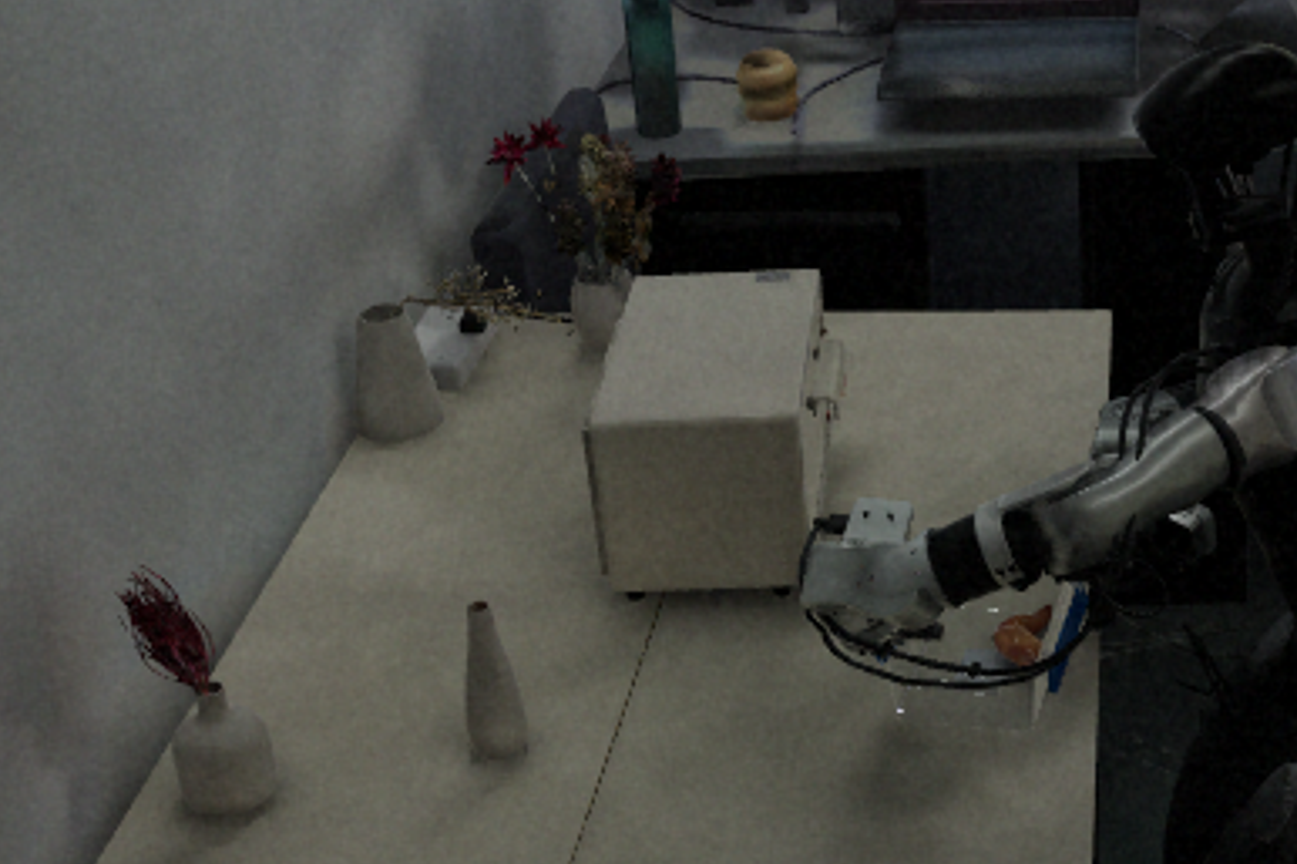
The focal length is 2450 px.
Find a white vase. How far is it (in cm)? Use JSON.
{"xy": [404, 398], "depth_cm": 246.1}
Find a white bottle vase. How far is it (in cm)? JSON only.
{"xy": [216, 774], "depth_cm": 189.7}
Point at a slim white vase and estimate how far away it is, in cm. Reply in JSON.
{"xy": [492, 737], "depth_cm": 195.3}
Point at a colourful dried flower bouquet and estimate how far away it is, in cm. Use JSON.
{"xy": [623, 203], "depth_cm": 244.8}
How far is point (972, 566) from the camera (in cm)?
175.3
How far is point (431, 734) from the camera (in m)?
2.01
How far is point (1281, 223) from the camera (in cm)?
187.3
